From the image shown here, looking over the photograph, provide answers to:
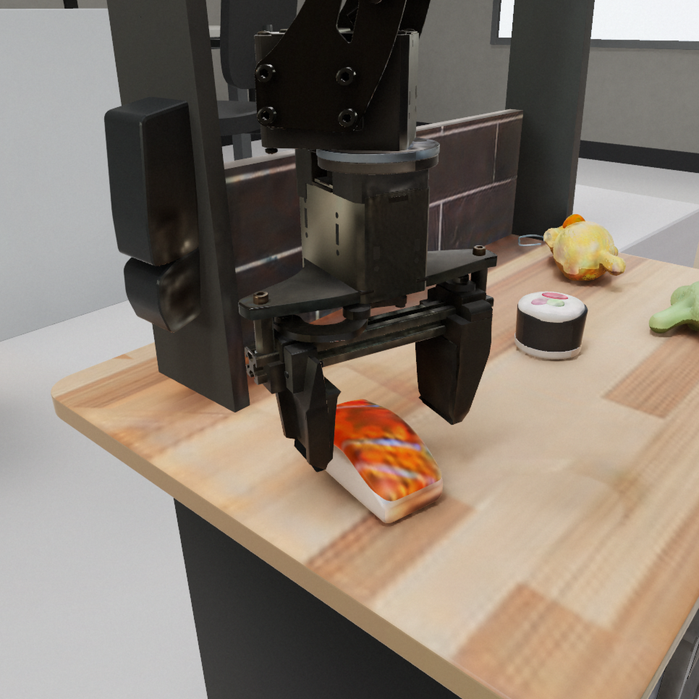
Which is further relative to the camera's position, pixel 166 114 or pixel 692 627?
pixel 692 627

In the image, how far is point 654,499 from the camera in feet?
0.852

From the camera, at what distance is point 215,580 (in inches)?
15.47

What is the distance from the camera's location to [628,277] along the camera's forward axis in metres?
0.476

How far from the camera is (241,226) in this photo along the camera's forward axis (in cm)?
35.2

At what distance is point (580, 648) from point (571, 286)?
1.002ft

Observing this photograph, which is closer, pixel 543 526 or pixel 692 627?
pixel 543 526

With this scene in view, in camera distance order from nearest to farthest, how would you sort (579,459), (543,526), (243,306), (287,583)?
1. (243,306)
2. (543,526)
3. (579,459)
4. (287,583)

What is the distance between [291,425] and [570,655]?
0.120m

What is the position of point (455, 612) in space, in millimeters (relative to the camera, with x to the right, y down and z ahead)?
(33, 83, 212)

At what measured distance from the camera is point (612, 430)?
0.303 m

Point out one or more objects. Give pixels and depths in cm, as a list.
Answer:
- orange salmon sushi (382, 455): 25.2 cm
- green broccoli (691, 307): 38.3 cm
- yellow plush duck (596, 257): 45.0 cm

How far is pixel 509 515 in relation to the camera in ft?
0.830

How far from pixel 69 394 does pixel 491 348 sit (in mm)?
223

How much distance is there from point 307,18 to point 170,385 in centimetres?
20.8

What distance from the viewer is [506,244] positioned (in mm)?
547

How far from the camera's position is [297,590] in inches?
13.07

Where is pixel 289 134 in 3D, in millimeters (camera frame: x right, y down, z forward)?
(-18, -66, 208)
